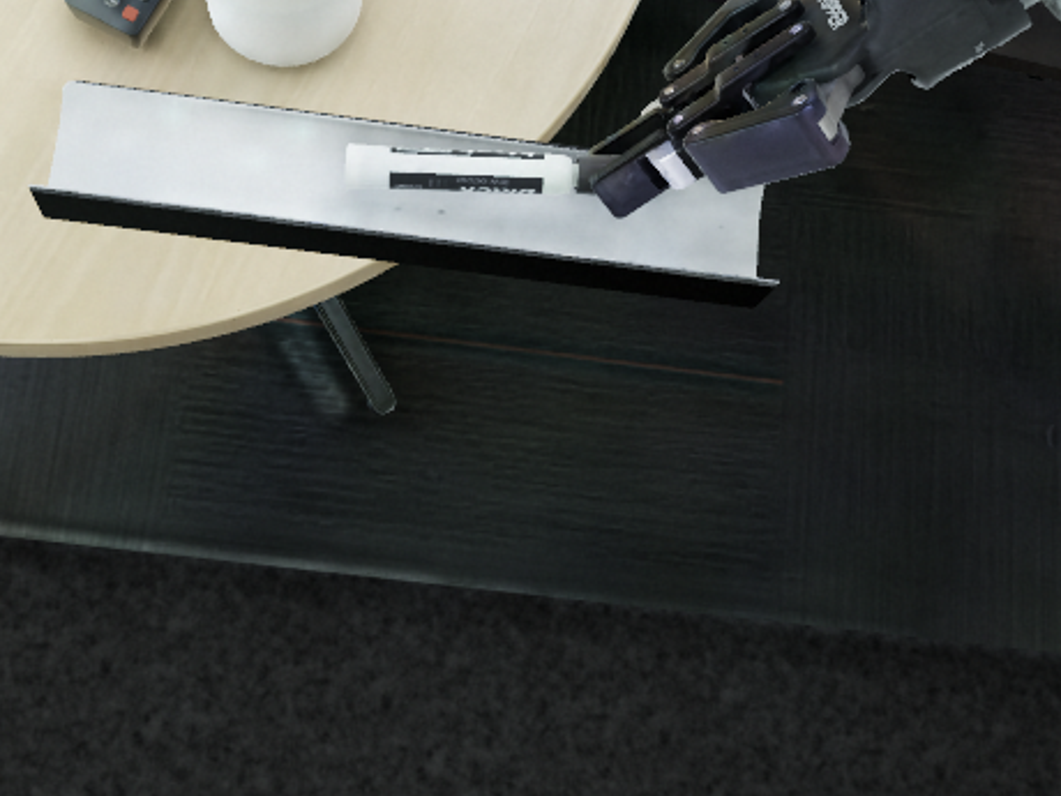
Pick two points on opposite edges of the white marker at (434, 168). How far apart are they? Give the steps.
Actual size ≈ 9.5 cm
Opposite edges: (345, 166), (578, 173)
Size in the image = sqrt((578 - 345)^2 + (173 - 166)^2) = 233 px
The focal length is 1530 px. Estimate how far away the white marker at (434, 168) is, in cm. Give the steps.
Depth = focal length * actual size / size in the image = 1530 * 9.5 / 233 = 62.4 cm
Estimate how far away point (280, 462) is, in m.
1.507
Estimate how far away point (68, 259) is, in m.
0.857
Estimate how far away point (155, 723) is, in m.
1.433
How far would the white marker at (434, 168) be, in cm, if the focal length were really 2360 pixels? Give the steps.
Depth = focal length * actual size / size in the image = 2360 * 9.5 / 233 = 96.2 cm
